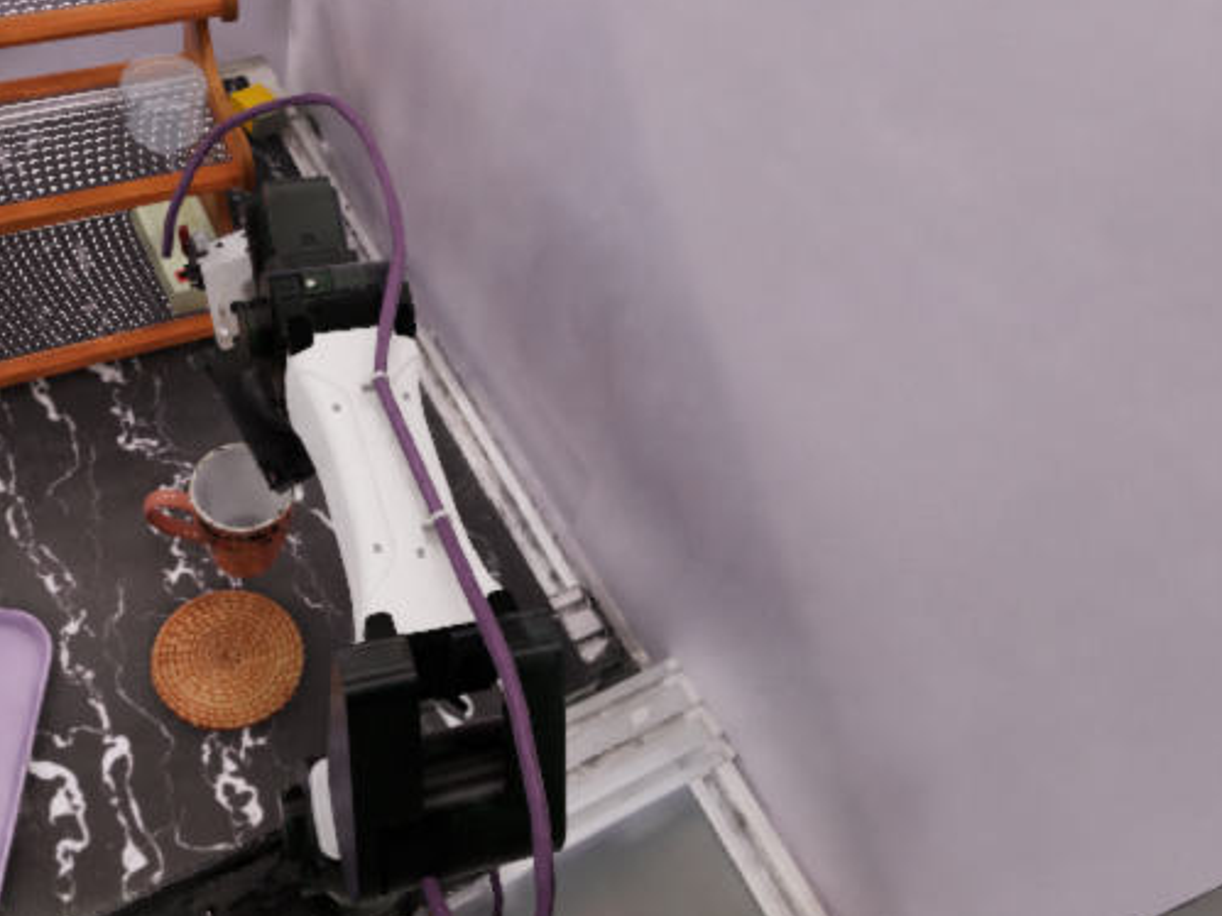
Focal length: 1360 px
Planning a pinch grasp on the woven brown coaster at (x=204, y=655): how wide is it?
10.9cm
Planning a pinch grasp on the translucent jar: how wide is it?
5.9cm
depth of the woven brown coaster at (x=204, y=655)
Close to 99.0cm.
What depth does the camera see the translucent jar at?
Maybe 102.9cm.
